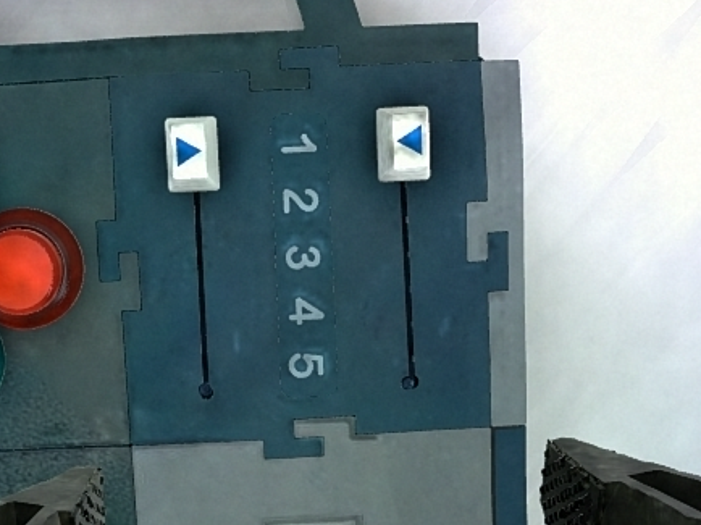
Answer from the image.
Operator: Quick one: fingertip distance to the spot at pixel [226, 377]?
Robot: 12 centimeters
Operator: Sideways, where's the spot at pixel [440, 306] compared to the fingertips?
Robot: 4 centimeters to the right
Operator: What is the forward (approach-axis) distance from the jaw tips to the spot at pixel [440, 306]?
Robot: 12 centimeters
